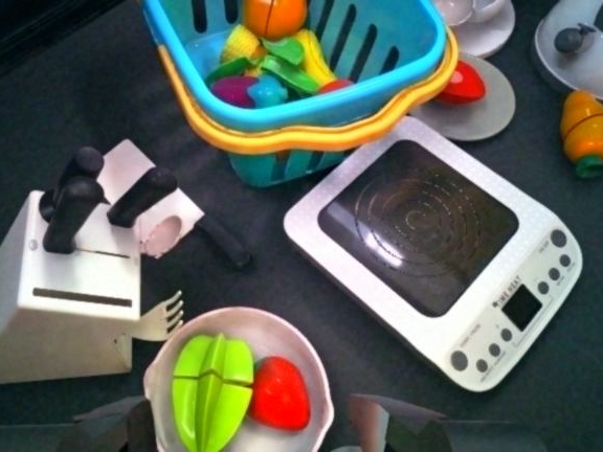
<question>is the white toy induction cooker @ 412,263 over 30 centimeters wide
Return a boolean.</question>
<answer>False</answer>
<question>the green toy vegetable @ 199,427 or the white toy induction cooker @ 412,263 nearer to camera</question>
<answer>green toy vegetable</answer>
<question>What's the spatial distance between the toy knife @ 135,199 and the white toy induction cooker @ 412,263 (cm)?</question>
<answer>20.5</answer>
